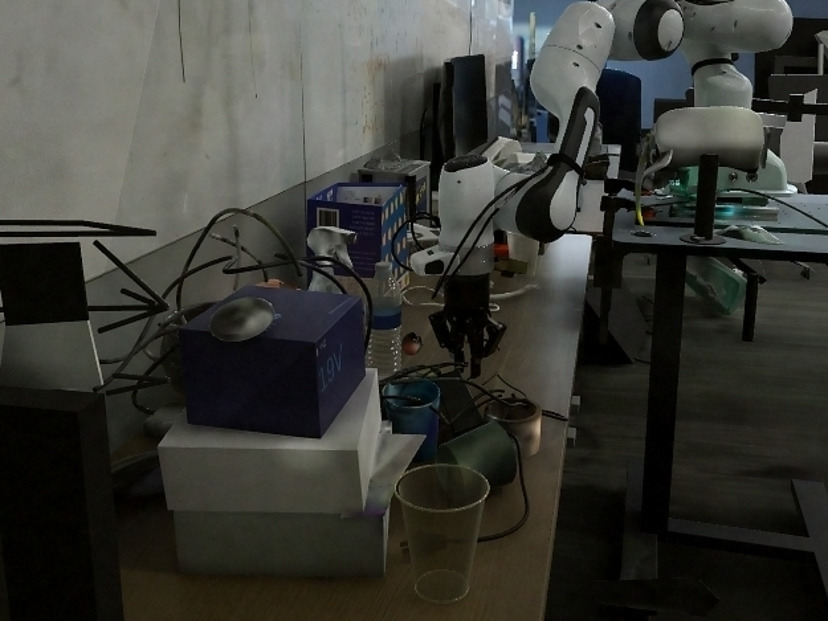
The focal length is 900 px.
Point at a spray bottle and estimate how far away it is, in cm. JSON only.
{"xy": [329, 236], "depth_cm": 143.4}
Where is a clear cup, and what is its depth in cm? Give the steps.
Pixel: (441, 576)
Edge pixels: (419, 595), (446, 465)
Size in pixels = √((446 - 419)² + (595 - 465)²) = 133 px
Actual size ≈ 13.3 cm
Distance from the camera = focal length × actual size / size in pixels = 900 × 13.3 / 133 = 90.0 cm
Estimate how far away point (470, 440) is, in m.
1.098
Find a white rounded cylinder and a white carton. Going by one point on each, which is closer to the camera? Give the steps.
White rounded cylinder: at (724, 135), depth ≈ 155.5 cm
White carton: at (333, 466), depth ≈ 91.6 cm
Compare the depths: 91.6 < 155.5
Answer: white carton
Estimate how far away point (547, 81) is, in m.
1.451
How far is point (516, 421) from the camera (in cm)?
120.8
